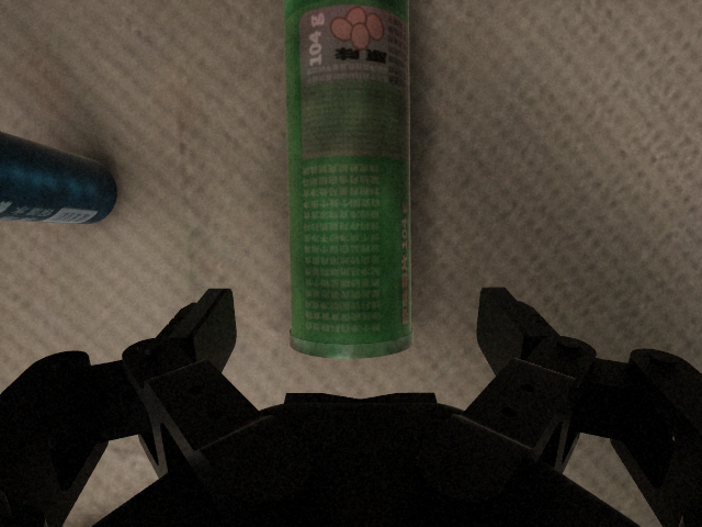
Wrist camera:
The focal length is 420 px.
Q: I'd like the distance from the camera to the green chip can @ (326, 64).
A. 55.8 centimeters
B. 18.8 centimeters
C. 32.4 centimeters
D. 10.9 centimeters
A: B
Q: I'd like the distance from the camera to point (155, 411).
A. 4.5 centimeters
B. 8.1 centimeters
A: B
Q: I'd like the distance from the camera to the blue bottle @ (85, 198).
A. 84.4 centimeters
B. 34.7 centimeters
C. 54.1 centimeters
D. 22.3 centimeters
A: D
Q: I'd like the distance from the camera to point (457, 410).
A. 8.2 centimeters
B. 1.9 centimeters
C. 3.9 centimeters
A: A
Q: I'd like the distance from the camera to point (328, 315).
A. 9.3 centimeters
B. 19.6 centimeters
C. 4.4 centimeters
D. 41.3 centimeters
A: B
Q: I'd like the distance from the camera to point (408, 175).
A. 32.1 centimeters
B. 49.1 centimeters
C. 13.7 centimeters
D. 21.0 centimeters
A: D
